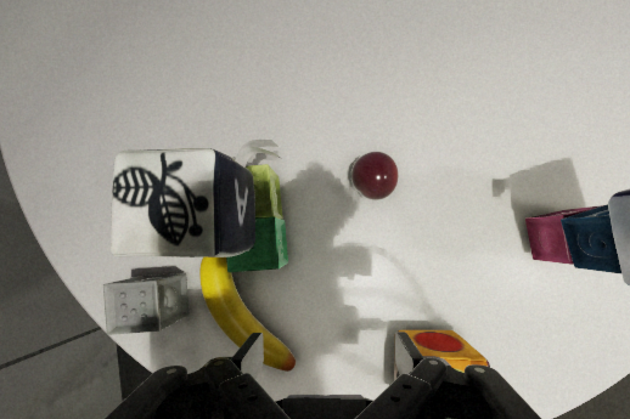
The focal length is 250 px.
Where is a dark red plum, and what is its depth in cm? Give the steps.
Pixel: (377, 175)
Edges: (375, 151), (375, 200)
Apparent size = 200 − 151 = 49 px
Real size ≈ 5.2 cm
Depth = focal length × real size ÷ apparent size = 250 × 5.2 ÷ 49 = 26.5 cm
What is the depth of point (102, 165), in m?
0.307
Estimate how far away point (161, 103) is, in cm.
30.7
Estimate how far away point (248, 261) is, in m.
0.262
